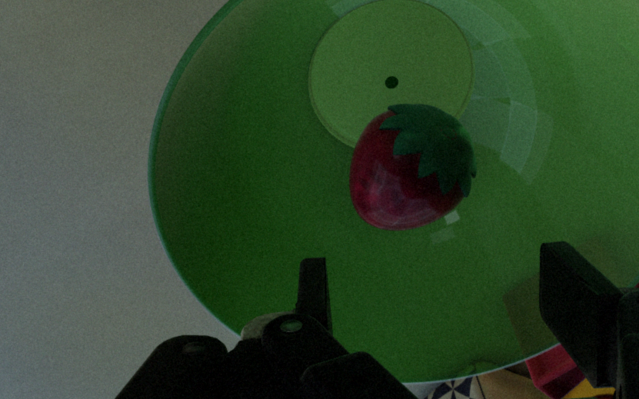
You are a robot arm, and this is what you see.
[request] Judging from the image, how far is point (411, 111) from point (160, 28)? [inches] Round it.
[reply] about 4 inches
[request] At what distance from the camera does point (160, 28) appear? [inches] Round it.
[reply] about 9 inches
[request] Estimate the camera's range to the red strawberry at (387, 191). [inches] Round it.
[reply] about 9 inches
